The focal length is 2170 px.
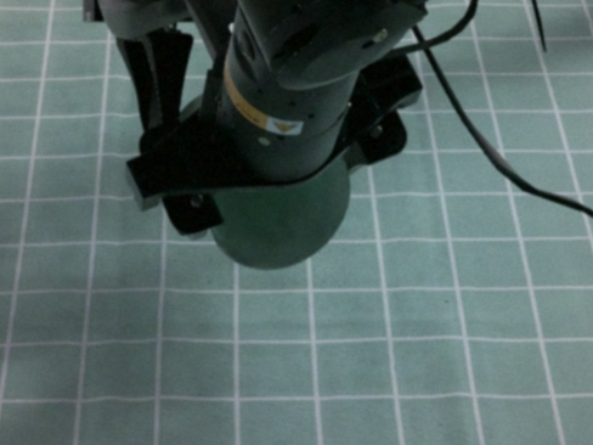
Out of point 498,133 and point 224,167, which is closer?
point 224,167

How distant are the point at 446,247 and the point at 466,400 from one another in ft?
0.457

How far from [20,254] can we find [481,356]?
10.27 inches

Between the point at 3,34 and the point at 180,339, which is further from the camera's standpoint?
the point at 3,34

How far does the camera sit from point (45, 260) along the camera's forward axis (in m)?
1.172

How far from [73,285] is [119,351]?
66mm

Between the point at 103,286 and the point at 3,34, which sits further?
the point at 3,34

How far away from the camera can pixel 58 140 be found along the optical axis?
4.206 ft

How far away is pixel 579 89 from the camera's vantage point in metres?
1.340

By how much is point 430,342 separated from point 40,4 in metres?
0.449

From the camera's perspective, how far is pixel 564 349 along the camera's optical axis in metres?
1.110

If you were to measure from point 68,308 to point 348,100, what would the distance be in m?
0.250

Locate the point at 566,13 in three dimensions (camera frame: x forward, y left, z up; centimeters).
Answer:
(142.7, -17.7, 13.7)

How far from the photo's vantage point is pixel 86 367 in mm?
1092

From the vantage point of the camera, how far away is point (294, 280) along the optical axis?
115.9 centimetres

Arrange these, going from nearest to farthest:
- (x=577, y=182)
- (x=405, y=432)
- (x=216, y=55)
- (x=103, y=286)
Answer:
(x=216, y=55), (x=405, y=432), (x=103, y=286), (x=577, y=182)

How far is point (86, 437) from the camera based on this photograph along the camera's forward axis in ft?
3.425

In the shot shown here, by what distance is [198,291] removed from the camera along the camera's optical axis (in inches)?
45.27

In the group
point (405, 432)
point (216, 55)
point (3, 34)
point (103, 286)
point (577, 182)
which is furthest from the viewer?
point (3, 34)

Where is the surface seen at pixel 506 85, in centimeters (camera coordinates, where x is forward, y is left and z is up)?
(134.3, -12.9, 8.4)

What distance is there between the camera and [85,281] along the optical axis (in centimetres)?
115.5

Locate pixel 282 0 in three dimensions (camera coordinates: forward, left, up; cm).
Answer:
(85.2, 0.5, 8.7)
